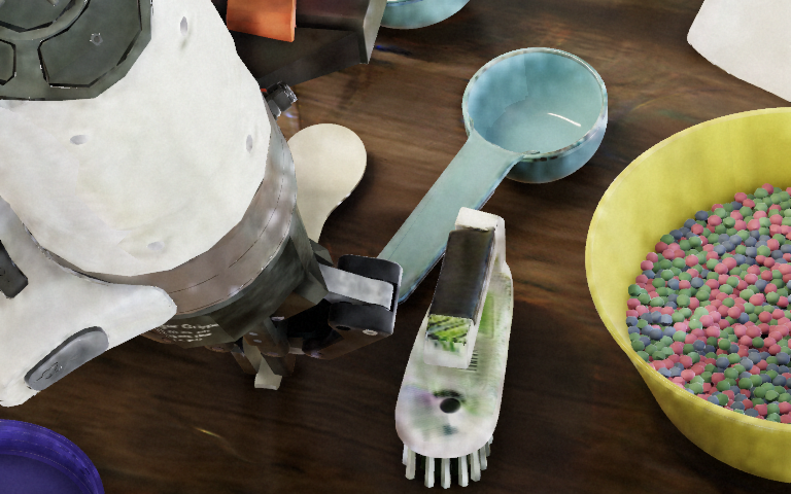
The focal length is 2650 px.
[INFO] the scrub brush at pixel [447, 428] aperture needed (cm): 3.7
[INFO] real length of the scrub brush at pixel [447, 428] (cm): 10.9
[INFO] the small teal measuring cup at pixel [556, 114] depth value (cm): 115.4
